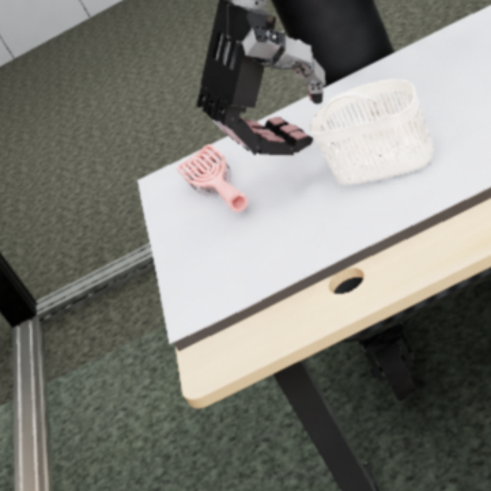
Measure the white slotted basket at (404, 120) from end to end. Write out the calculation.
Physical span ≈ 15.2 cm
Edges: (321, 150), (422, 116)
Apparent span = √((422 − 321)² + (150 − 116)²) = 107 px
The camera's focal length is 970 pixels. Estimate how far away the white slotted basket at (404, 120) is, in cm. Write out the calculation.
Distance from the camera = focal length × physical span ÷ apparent span = 970 × 15.2 ÷ 107 = 137.8 cm
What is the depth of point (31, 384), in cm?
253.5
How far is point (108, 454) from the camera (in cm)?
224.9
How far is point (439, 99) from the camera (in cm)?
151.7
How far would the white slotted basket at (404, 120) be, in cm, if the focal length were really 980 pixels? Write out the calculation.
Distance from the camera = focal length × physical span ÷ apparent span = 980 × 15.2 ÷ 107 = 139.2 cm
